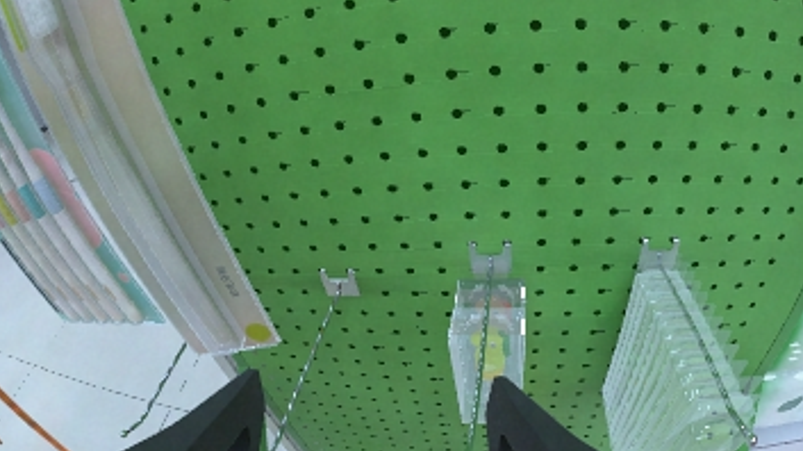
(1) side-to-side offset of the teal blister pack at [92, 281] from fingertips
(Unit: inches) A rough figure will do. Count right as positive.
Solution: -7
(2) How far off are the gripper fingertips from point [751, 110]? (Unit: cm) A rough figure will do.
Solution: 27
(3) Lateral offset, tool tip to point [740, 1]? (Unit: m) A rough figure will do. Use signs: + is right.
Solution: +0.20
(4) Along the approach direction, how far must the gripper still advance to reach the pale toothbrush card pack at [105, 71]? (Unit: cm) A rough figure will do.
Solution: 7
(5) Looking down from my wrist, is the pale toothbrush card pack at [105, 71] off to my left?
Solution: yes
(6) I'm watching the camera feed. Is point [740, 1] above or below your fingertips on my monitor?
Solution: above
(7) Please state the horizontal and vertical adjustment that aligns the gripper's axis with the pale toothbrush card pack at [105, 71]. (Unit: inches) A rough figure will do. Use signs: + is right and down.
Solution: -4, -3
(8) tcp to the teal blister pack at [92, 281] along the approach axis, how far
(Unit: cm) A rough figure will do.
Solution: 11
